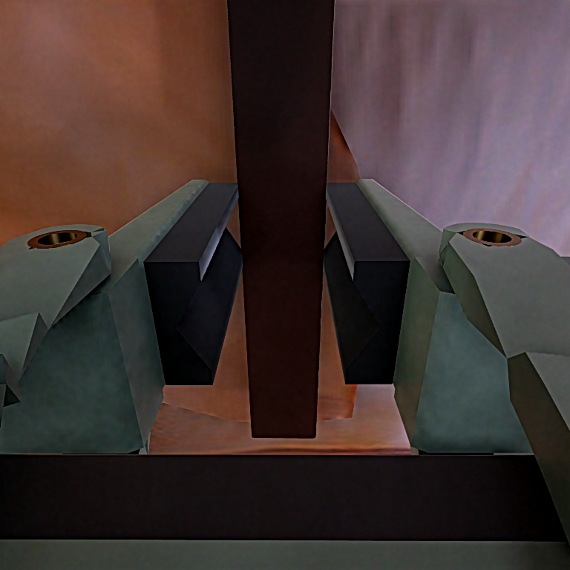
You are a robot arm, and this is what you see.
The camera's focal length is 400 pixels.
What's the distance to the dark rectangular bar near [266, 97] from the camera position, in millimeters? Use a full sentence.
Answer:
Measured from the camera, the dark rectangular bar near [266, 97] is 87 millimeters away.
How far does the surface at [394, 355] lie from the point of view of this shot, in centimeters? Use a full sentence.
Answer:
From the lens, the surface at [394, 355] is about 6.1 centimeters away.
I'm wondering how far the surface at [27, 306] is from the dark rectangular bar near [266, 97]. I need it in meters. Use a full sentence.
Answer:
The distance from the dark rectangular bar near [266, 97] to the surface at [27, 306] is 0.070 meters.
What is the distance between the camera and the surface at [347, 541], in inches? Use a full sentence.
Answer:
The distance from the camera to the surface at [347, 541] is 0.8 inches.
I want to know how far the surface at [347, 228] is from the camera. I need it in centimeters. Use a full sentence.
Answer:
From the lens, the surface at [347, 228] is about 6.6 centimeters away.
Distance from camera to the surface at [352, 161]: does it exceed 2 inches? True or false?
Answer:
True
